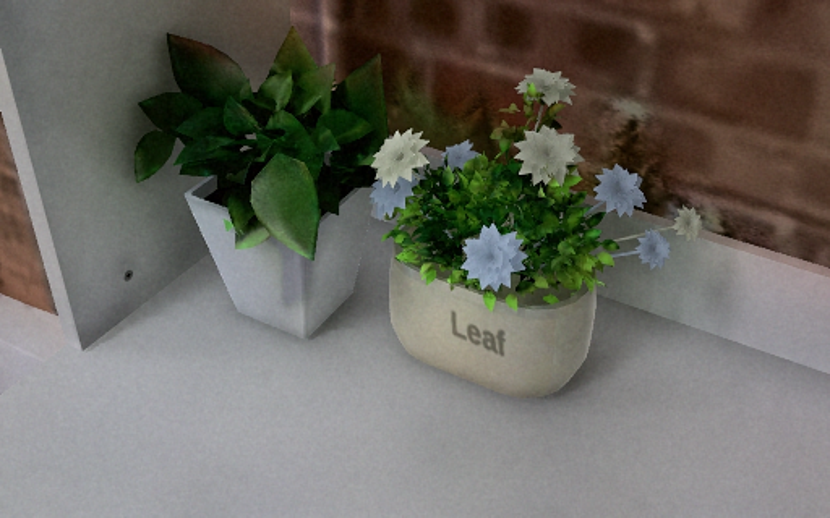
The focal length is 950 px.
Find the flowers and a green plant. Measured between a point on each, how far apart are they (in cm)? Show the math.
Flowers: at (534, 314), depth ≈ 58.3 cm
Green plant: at (295, 237), depth ≈ 54.6 cm
Gap in the image plane ≈ 14.8 cm
Depth gap = 58.3 - 54.6 = 3.7 cm
Distance = √(gap in the image plane² + depth gap²) = √(14.8² + 3.7²) = 15.3 cm
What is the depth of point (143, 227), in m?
0.678
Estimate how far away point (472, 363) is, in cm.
62.6
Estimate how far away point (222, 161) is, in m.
0.590
